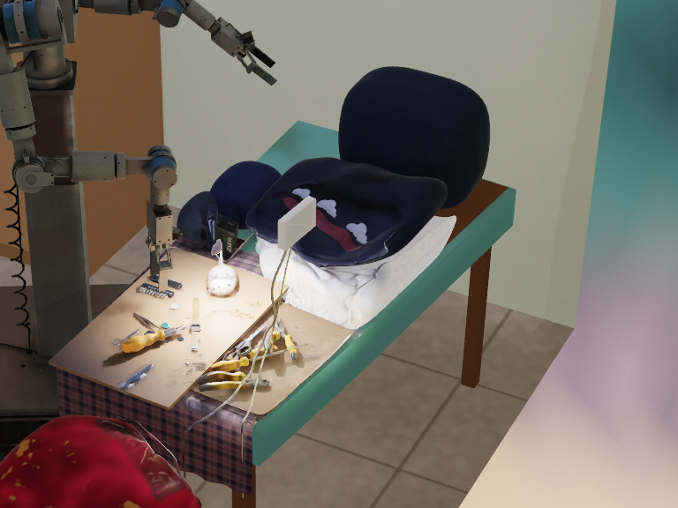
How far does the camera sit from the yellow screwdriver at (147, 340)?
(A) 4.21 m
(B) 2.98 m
A
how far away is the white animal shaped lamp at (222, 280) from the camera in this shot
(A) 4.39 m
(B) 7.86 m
A
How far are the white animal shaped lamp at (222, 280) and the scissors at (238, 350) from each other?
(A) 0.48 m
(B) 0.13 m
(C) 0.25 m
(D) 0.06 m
C
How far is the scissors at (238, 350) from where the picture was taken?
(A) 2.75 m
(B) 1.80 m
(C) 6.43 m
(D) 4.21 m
D
